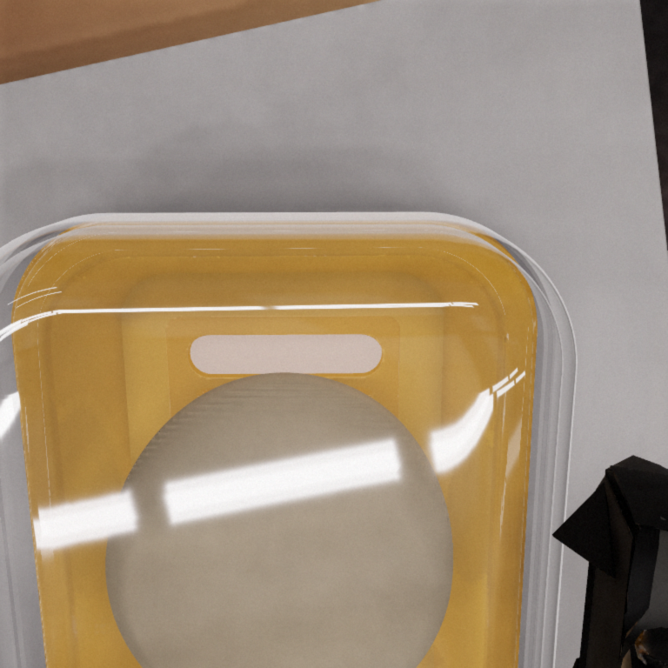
(1) Along the viewing direction, how far away is the surface at <599, 455>, in inches? Return JSON.
Solution: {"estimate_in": 6.8}
(2) For the surface at <642, 491> and the surface at <572, 314>, whose distance to the camera is larger? Return JSON.
Solution: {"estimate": "surface at <572, 314>"}
(3) Checking: how far is the surface at <549, 211> from my camera right now, in inches? Return JSON.
Solution: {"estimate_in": 6.3}
(4) How far does the surface at <234, 139> lie from the point of view of this shot, in inches? Return JSON.
Solution: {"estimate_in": 6.2}
(5) For the log: distance between the surface at <599, 455> and the surface at <642, 491>, in inches? Return JSON.
Solution: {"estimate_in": 3.0}
